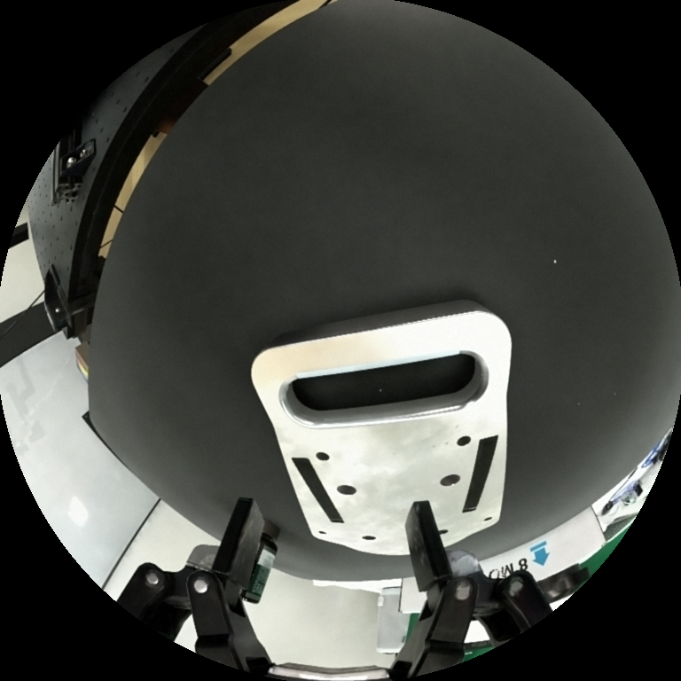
Looking at pixel (493, 526) and the metal plate at (413, 450), what sits nearer the lens is the metal plate at (413, 450).
The distance of the metal plate at (413, 450) from pixel (419, 492) is about 4.8 cm.
The vector from pixel (397, 306) to pixel (493, 526) has a length of 30.4 cm.
Between pixel (327, 349) and pixel (200, 338), the greater distance from the camera belongs to pixel (200, 338).
The estimated depth of pixel (403, 488) from the camera is 13.1 cm.
The direct distance between pixel (327, 349) and pixel (403, 488) works out to 10.9 cm.
